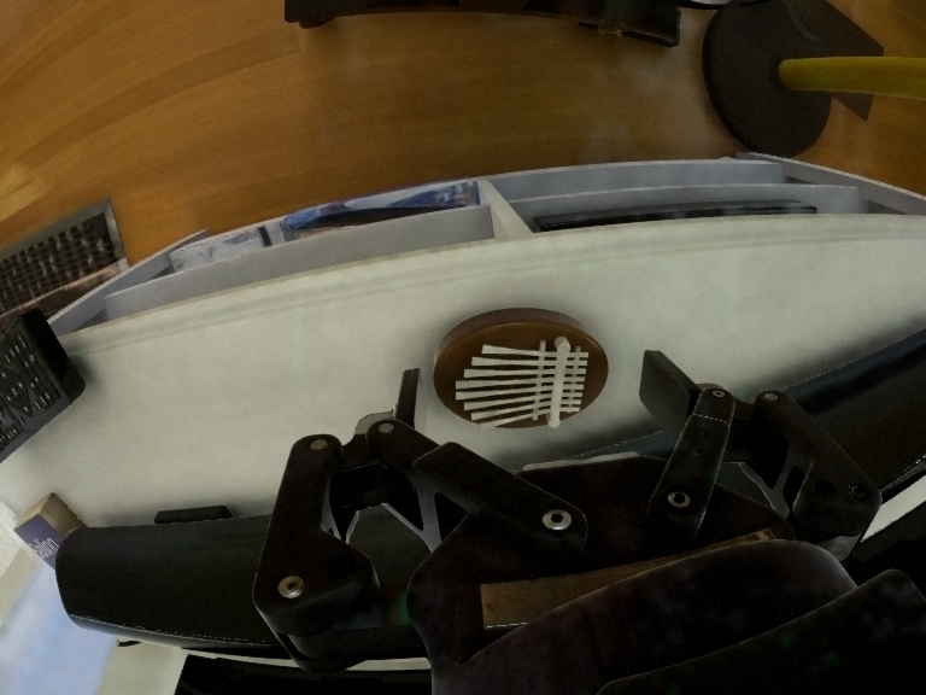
Prompt: In the wrist camera image, what side-to-side and up-down translation aligns the tool tip with pixel 332,385? Tell me briefly.
Response: That's 85 mm to the left and 11 mm down.

Prompt: If the gripper moves 20 mm in the direction it points, is it still short of pixel 227,386, or not?
Response: nope

Prompt: how far is pixel 227,386 off the gripper centerline, left or right? Tell me briefly.
Response: From here, 138 mm to the left.

Prompt: Is the target, pixel 892,337, left or right of where the fingers are? Tell me briefly.
Response: Pretty sure it's right.

Prompt: How deep is pixel 332,385 relative to the fingertips, in the gripper's pointing direction? Tell me briefly.
Response: About 10 mm, forward only.

Prompt: Along the approach vector, what's the offset from the TCP to pixel 892,337? Tell me briefly.
Response: Estimated 7 mm.

